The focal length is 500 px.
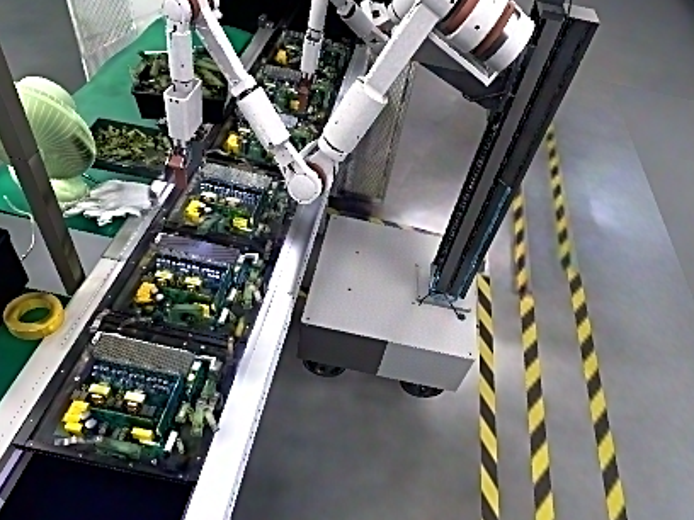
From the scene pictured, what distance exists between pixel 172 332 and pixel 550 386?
62.73 inches

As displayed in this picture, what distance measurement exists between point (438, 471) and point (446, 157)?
2.016 meters

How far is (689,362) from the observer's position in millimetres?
2210

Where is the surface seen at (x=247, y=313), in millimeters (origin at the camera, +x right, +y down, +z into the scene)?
(-214, 121, 1067)

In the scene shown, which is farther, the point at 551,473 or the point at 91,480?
the point at 551,473

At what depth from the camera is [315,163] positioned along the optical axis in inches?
40.02

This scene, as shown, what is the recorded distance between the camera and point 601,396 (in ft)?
6.554

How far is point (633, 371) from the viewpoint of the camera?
6.972 feet

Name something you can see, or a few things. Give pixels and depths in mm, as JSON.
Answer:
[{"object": "white glove", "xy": [119, 203], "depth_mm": 1207}, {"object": "dark circuit board tray", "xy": [279, 221], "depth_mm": 1296}]

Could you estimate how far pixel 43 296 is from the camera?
38.21 inches

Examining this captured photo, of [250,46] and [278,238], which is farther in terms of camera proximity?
[250,46]

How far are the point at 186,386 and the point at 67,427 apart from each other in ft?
0.667

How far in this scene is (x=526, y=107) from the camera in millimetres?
1269

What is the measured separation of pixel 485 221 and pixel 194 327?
890 mm

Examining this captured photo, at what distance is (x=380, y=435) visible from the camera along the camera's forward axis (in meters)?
1.723

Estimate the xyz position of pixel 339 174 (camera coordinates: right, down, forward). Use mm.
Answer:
(-39, -387, 2480)

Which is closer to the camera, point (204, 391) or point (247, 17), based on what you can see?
point (204, 391)

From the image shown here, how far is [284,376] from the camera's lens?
1.848 m
